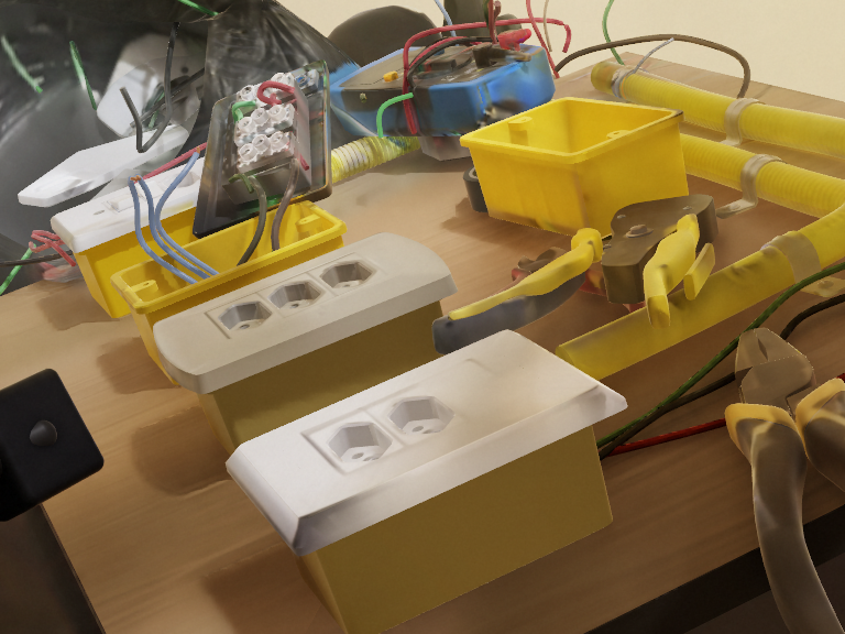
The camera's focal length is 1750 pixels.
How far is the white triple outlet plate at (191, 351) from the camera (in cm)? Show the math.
Actual size ≈ 12.1 cm
Edges: (162, 365), (437, 254)
Size in pixels = √((437 - 162)² + (365 - 254)²) = 297 px
Depth = focal length · actual size / size in pixels = 1750 · 12.1 / 297 = 71.3 cm
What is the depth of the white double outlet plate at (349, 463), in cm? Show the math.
Actual size ≈ 11.4 cm
Edges: (256, 507), (570, 364)
Size in pixels = √((570 - 256)² + (507 - 364)²) = 345 px
Depth = focal length · actual size / size in pixels = 1750 · 11.4 / 345 = 57.8 cm
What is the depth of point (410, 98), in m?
1.011
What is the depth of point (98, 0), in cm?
113.2
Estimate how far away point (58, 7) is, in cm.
111.6
